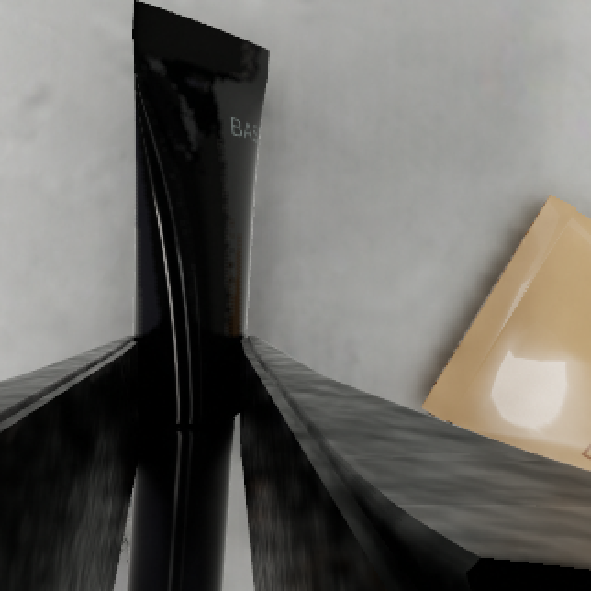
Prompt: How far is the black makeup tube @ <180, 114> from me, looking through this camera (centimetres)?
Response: 8.2 cm

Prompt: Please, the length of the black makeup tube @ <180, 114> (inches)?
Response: 2.4 in

